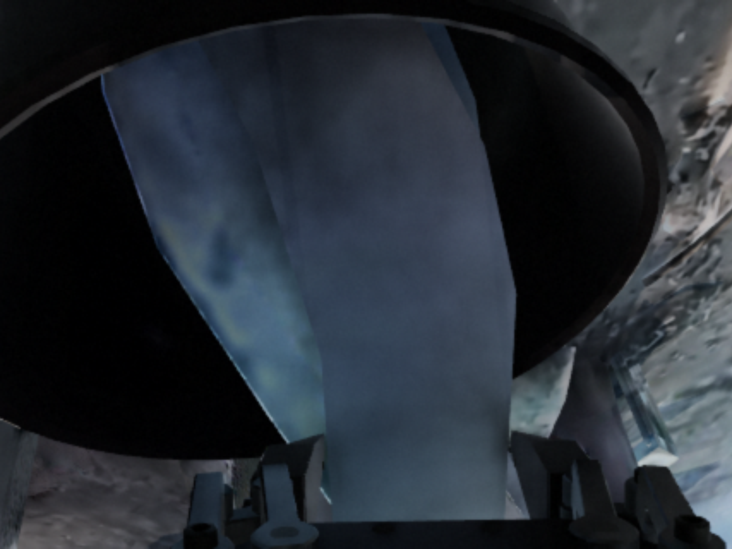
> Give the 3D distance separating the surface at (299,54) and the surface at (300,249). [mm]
Best guess: 58 mm.
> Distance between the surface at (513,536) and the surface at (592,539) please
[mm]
About 20 mm apart.
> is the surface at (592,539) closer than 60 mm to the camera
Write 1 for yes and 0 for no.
0
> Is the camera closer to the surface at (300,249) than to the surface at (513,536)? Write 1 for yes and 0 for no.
0
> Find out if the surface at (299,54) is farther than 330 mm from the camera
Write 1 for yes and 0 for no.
0
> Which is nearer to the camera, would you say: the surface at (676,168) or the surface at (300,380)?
Should be the surface at (300,380).
